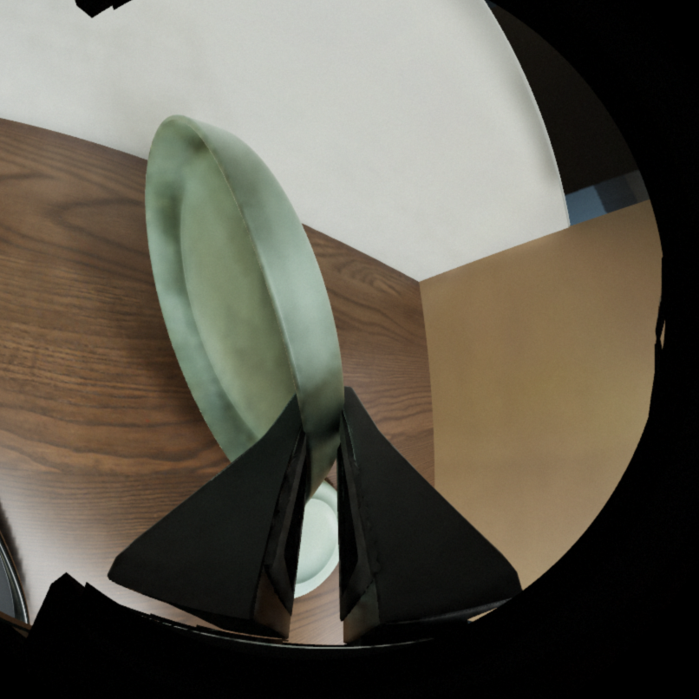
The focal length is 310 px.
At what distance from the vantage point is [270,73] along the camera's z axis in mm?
194

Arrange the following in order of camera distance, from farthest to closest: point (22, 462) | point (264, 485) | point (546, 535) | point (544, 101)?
point (546, 535), point (544, 101), point (22, 462), point (264, 485)

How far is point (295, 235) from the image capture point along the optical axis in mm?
68

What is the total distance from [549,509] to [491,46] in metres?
0.680

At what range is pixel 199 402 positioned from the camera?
0.655 feet

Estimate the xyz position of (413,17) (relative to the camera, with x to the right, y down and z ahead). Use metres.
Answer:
(0.063, -0.261, 0.145)

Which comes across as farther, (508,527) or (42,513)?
(508,527)

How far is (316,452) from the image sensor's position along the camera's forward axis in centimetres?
7.5

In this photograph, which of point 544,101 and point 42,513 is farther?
point 544,101

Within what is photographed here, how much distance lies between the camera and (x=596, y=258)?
17.10 inches

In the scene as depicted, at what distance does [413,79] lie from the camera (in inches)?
8.31

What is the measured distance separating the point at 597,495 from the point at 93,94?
0.893m

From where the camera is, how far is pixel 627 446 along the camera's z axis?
1.228 ft

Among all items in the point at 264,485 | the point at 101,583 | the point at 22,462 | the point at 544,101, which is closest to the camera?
the point at 264,485

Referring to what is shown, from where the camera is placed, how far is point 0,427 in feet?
0.447

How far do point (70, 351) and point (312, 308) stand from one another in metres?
0.272

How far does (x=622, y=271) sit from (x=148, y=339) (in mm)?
712

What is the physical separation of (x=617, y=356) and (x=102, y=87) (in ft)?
2.585

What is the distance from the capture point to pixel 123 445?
0.227 meters

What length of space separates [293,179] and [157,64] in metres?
0.222

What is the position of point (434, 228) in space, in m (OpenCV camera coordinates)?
(0.147, -0.200, 0.488)

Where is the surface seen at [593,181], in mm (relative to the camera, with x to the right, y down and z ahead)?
(439, -272, 374)
